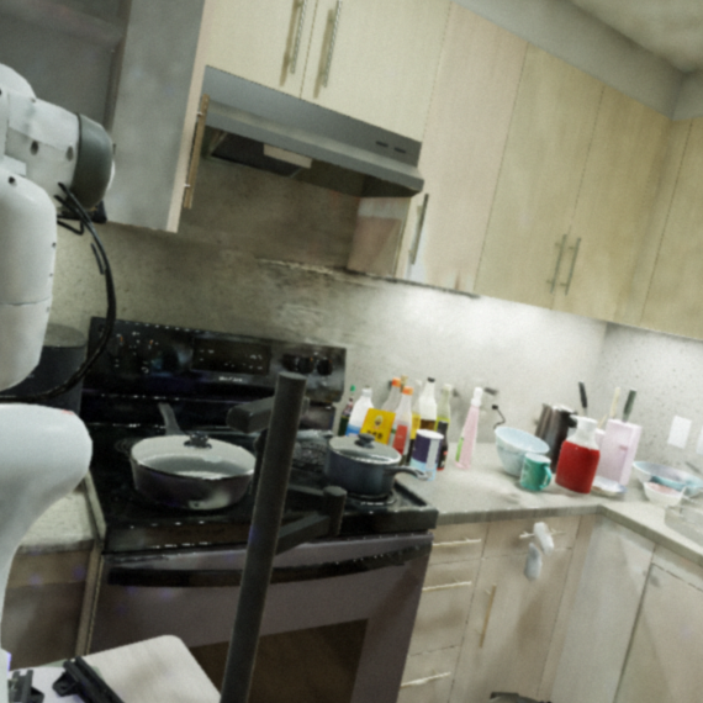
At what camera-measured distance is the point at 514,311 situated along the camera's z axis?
2366 millimetres

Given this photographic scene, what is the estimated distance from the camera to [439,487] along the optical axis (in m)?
1.77

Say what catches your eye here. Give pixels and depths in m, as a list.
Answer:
- grey cabinet panel (147, 99): 1.138 m
- pan (237, 487): 1.200 m
- door (358, 41): 1.501 m

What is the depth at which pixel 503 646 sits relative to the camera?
1865 mm

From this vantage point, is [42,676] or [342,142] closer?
[42,676]

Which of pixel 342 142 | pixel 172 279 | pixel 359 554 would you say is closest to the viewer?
pixel 359 554

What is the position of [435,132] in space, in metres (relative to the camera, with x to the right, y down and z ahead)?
(0.241, -0.624, 1.670)

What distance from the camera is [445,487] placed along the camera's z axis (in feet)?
5.86

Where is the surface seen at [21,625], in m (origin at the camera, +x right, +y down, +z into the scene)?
(-0.624, 0.519, 1.133)

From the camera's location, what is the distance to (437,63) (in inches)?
63.95

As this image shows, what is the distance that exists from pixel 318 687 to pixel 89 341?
100.0cm

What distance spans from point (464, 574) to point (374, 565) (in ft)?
1.75

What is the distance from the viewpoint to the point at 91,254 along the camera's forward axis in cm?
158.3

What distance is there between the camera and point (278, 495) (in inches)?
27.83

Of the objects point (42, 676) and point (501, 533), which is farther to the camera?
point (501, 533)

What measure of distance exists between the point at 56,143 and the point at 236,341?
1.14 meters

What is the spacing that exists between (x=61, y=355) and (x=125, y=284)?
354 mm

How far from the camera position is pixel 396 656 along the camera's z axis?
4.777 feet
